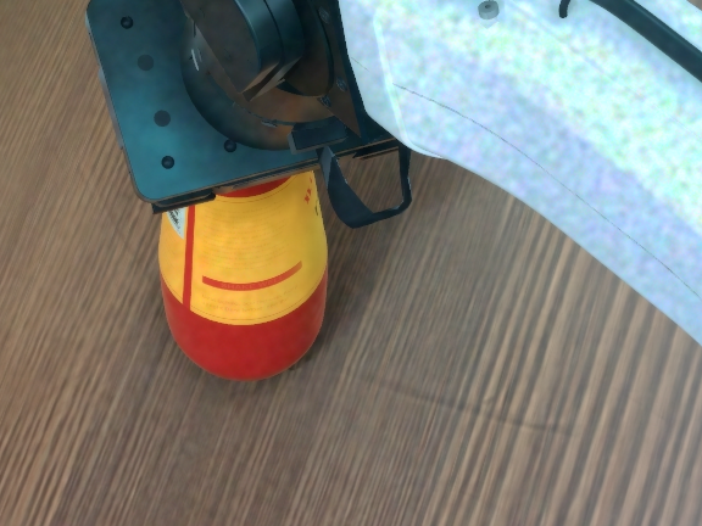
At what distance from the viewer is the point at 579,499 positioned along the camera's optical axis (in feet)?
3.724

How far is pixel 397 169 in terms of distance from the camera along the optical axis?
3.953ft

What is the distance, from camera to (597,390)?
115.8 cm

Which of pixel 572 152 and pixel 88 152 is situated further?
pixel 88 152

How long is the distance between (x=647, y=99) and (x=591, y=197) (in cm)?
3.0

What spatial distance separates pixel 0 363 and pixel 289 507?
0.399ft

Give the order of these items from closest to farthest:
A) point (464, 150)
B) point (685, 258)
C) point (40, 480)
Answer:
point (685, 258) < point (464, 150) < point (40, 480)

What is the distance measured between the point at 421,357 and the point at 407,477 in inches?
1.98

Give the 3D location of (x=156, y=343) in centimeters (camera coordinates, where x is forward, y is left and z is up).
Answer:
(116.4, 7.2, -3.0)

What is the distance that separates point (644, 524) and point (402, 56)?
416mm

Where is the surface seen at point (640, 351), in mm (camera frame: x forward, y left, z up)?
(1167, -108, -33)

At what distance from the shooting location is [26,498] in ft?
3.707

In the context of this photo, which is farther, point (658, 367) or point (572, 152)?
point (658, 367)

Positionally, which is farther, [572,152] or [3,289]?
[3,289]

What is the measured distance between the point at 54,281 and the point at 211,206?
13.5cm

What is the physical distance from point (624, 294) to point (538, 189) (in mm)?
447

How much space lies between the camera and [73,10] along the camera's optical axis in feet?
4.065

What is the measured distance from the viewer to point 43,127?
1211mm

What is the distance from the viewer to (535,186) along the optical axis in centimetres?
73.8

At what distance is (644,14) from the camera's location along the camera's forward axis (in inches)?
27.78

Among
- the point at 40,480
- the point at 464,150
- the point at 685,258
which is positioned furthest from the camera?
the point at 40,480

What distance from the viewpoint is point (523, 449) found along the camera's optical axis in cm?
114.5

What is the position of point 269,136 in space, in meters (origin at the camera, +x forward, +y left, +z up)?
(0.928, 0.024, 0.037)
